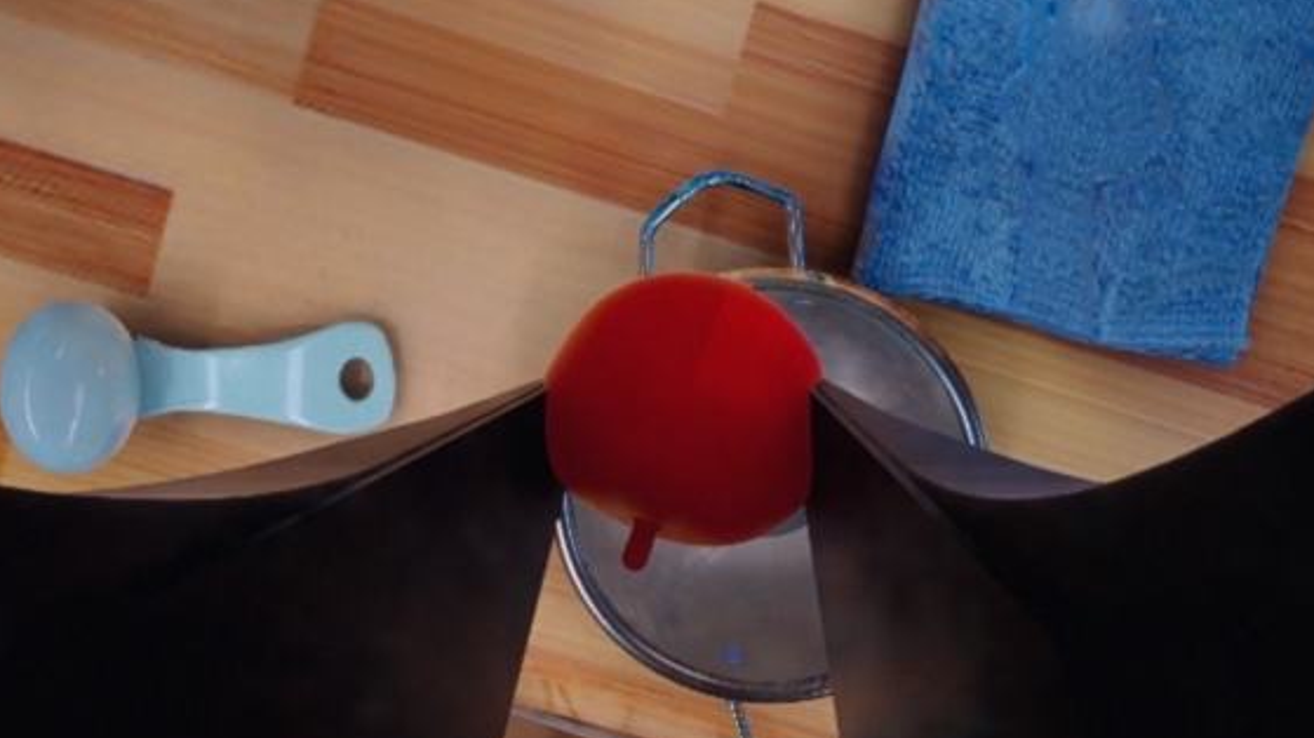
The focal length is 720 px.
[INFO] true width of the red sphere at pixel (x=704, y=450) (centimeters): 4.2
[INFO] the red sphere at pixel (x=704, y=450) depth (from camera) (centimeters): 9.4
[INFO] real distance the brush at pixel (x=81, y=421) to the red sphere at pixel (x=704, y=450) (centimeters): 15.5
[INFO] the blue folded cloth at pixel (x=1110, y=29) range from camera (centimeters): 17.1
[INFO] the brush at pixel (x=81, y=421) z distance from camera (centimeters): 15.9
